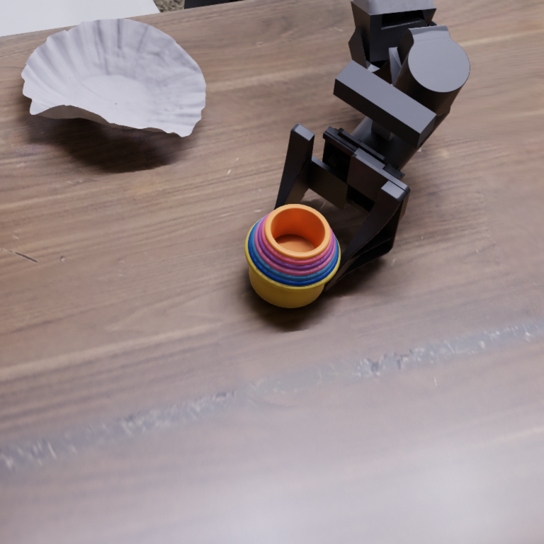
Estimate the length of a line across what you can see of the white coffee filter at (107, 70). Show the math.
Real size ≈ 17.7 cm
Edges: (27, 59), (206, 85)
Size in the image = √((206 − 27)² + (85 − 59)²) = 181 px
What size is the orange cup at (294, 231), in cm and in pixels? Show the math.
Real size ≈ 5.9 cm
Edges: (264, 231), (330, 231)
Size in the image = 330 − 264 = 66 px
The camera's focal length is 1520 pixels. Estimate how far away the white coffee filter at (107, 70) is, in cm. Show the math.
Distance from the camera = focal length × real size / size in the image = 1520 × 17.7 / 181 = 148.6 cm
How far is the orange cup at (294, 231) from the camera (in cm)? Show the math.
Distance from the camera = focal length × real size / size in the image = 1520 × 5.9 / 66 = 135.9 cm
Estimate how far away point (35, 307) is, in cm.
135.4
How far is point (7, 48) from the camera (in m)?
1.54
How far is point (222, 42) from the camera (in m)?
1.57
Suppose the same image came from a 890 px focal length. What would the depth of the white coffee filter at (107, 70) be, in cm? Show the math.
Distance from the camera = focal length × real size / size in the image = 890 × 17.7 / 181 = 87.0 cm
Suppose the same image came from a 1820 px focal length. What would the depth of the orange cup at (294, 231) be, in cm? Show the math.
Distance from the camera = focal length × real size / size in the image = 1820 × 5.9 / 66 = 162.7 cm
